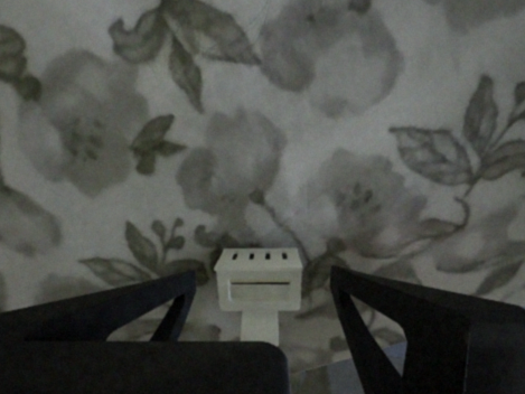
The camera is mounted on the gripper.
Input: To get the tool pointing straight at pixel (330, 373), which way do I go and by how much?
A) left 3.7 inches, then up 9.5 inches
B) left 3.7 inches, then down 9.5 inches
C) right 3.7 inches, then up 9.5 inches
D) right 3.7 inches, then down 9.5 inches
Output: D
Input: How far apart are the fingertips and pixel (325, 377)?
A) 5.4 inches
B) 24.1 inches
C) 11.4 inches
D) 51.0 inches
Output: C
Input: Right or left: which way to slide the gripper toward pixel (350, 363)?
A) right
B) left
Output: A
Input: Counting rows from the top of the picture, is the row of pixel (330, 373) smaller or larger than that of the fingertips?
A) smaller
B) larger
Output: B
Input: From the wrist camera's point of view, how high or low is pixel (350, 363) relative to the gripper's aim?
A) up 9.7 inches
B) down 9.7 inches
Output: B
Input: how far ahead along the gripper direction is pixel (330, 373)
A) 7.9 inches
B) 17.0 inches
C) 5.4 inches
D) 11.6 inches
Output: C
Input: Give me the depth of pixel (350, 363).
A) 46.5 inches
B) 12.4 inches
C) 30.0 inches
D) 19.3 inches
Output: B
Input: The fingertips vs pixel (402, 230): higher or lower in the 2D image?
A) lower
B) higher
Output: A
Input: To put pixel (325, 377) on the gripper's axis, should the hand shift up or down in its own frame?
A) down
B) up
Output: A
